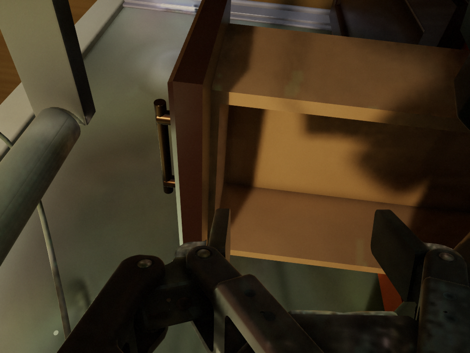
the spot at (444, 116) in-plane gripper correction (mm; positive means right and down):
102, -40
the spot at (239, 49) left-right relation to gripper:
left
gripper lateral delta to the spot at (410, 108) (mm; use signs: + is right):
82
TCP to the spot at (444, 116) along tool axis (mm):
78
the spot at (239, 49) depth (mm):
272
the spot at (239, 49) above/below tool axis (wrist cam) (mm; use signs: + is down):
-82
